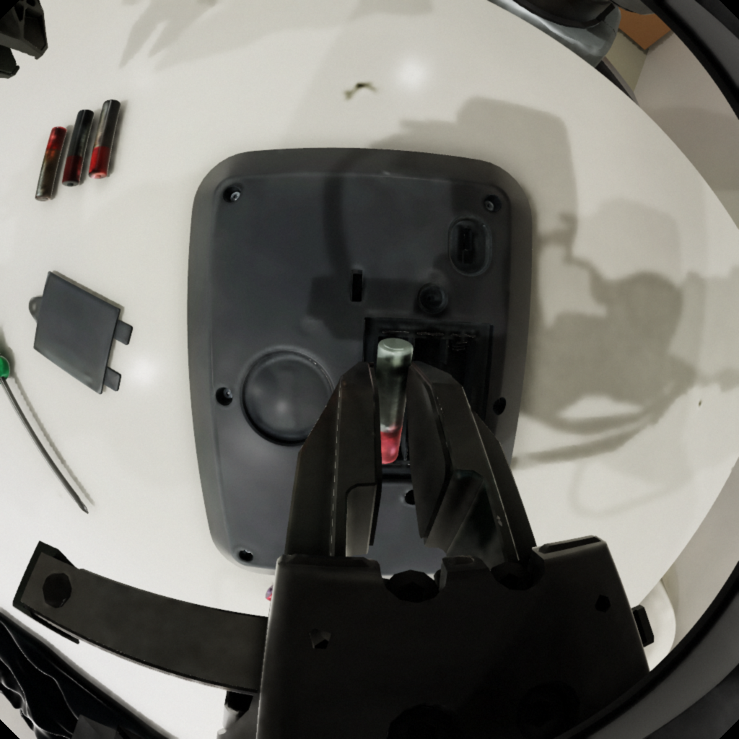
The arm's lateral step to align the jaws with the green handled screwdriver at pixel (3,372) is 22.5 centimetres to the left.
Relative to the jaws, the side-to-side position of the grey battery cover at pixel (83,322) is 14.7 centimetres to the left.
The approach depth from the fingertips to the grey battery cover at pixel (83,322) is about 3.2 centimetres.
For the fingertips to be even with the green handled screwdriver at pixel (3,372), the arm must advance 1.6 centimetres.
